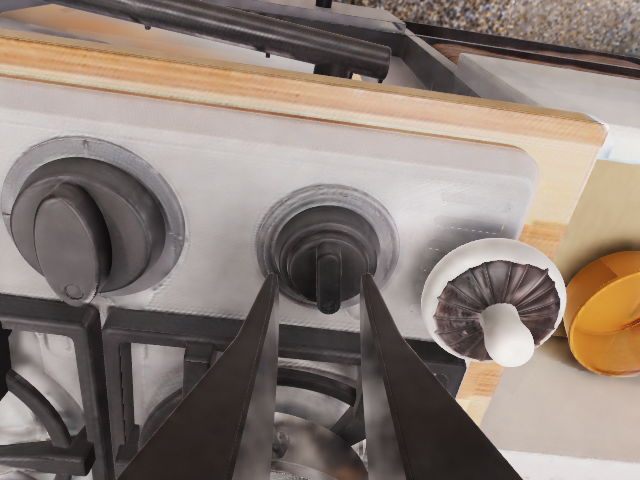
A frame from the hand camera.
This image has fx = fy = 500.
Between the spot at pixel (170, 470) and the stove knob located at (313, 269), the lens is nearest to the spot at pixel (170, 470).
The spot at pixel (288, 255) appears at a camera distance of 16cm.
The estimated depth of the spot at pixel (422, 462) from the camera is 9cm.
